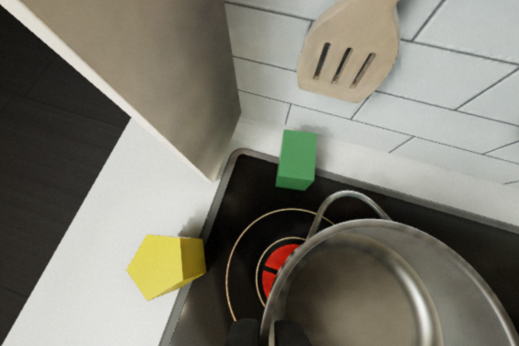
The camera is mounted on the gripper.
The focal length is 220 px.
- Aim at the yellow block located at [153, 273] image vertical direction: up
- Aim at the green block located at [292, 146] image vertical direction: up
- estimated depth of the yellow block located at [153, 273]: 14.0 cm
- the yellow block located at [153, 273] sideways distance from gripper: left: 7.0 cm
- lateral correction for the green block located at [292, 146]: right
- fingertips to the green block located at [292, 146] along approach axis: 5.5 cm
